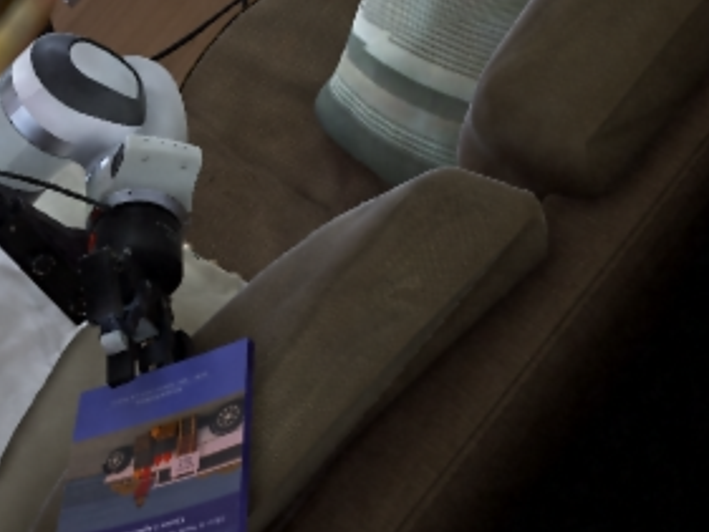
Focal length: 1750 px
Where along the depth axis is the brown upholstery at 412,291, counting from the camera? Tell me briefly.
Looks like 1.27 m.

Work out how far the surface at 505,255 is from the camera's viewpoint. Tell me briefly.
Around 1.29 m.

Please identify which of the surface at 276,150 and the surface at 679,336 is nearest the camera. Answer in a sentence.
The nearer one is the surface at 679,336.

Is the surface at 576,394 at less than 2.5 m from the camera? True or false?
true

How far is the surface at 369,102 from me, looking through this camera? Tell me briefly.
1.85 m, roughly.

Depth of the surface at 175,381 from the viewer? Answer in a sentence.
The camera is 1.34 m from the surface at 175,381.

